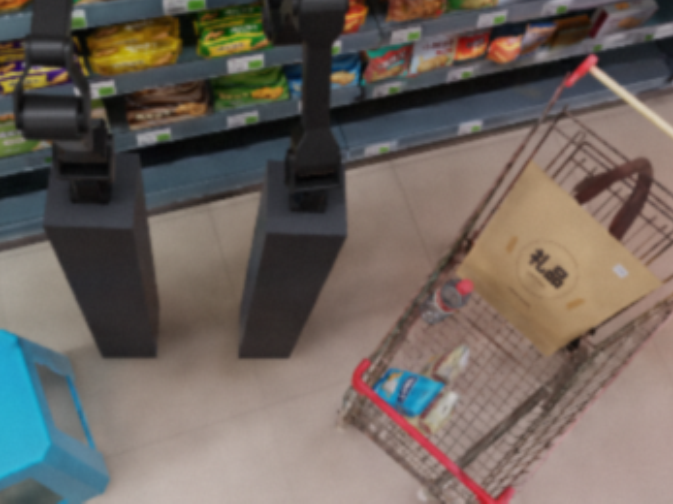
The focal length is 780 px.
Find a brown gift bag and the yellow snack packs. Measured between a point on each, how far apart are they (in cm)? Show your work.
Brown gift bag: pixel (547, 237), depth ~ 172.2 cm
Yellow snack packs: pixel (111, 55), depth ~ 163.1 cm
Gap in the image plane ~ 100.5 cm
Depth gap = 172.2 - 163.1 = 9.1 cm
Total distance = sqrt(gap in the image plane**2 + depth gap**2) = sqrt(100.5**2 + 9.1**2) = 100.9 cm
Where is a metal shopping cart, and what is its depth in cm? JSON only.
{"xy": [559, 377], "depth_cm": 187.8}
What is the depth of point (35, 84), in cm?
160.9
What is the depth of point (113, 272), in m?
1.484
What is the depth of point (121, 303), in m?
1.663
